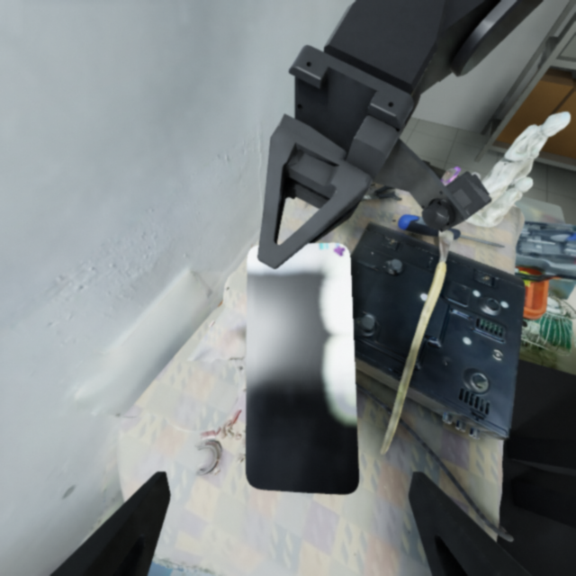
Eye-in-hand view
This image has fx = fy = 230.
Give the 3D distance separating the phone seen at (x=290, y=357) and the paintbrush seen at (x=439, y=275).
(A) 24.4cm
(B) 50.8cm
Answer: (A) 24.4cm
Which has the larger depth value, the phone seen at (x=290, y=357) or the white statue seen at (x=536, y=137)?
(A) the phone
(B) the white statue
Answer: (B) the white statue
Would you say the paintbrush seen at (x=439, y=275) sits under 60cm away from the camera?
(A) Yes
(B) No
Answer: (A) Yes
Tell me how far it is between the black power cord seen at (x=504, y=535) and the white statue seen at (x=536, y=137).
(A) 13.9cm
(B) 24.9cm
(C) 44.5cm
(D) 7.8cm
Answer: (C) 44.5cm
